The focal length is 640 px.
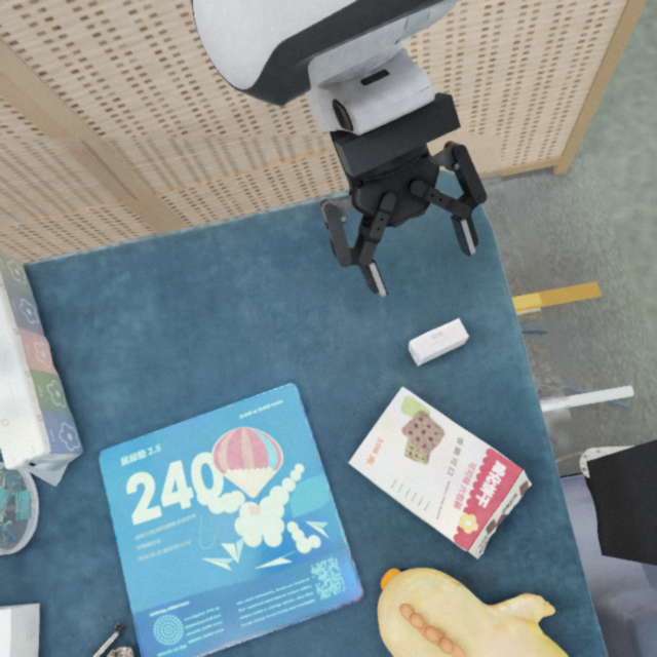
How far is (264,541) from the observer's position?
691 millimetres

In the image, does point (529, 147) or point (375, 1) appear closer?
point (375, 1)

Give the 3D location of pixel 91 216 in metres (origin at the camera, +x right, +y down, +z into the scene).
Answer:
(-0.506, -0.240, 1.363)

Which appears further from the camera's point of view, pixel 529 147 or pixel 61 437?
pixel 529 147

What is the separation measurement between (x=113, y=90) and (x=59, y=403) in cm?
53.2

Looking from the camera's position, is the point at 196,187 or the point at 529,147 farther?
the point at 529,147

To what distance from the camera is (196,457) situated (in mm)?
725

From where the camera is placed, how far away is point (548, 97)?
1291 millimetres

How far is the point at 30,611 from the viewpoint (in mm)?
680

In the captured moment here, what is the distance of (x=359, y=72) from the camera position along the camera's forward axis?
481 millimetres

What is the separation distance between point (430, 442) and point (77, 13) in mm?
725

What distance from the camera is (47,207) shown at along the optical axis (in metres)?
1.313

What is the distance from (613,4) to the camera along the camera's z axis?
107.1 centimetres

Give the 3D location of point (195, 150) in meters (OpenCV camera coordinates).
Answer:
(-0.251, -0.336, 1.204)

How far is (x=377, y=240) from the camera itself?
22.44 inches

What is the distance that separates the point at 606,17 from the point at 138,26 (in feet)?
2.563

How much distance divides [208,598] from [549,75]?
109.7cm

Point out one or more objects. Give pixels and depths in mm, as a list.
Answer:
- small white box (425, 349): 695 mm
